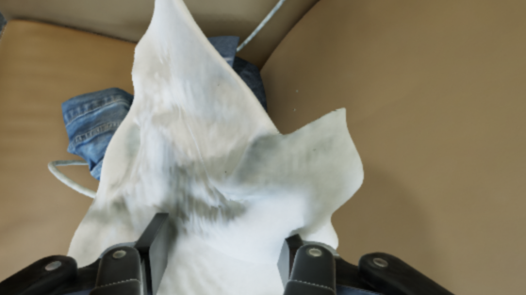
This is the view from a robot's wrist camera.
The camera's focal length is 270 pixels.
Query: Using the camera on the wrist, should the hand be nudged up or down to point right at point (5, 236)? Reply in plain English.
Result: Needs to go down.
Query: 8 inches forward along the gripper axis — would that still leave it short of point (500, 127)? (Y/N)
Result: N
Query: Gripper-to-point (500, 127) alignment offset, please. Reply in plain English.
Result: Shift 9.3 inches to the right and 1.7 inches up.
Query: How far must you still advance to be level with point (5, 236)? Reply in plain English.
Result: Still 8.6 inches.
